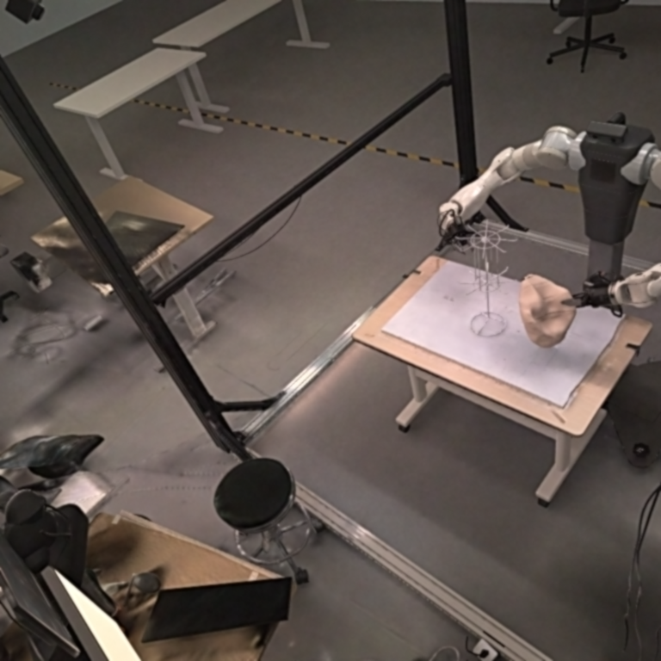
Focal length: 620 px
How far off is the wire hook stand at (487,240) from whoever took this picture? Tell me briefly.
It's about 2.18 m away.
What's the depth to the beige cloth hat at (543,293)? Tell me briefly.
That's 2.16 m.
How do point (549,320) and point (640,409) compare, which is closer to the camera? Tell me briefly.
Closer: point (549,320)
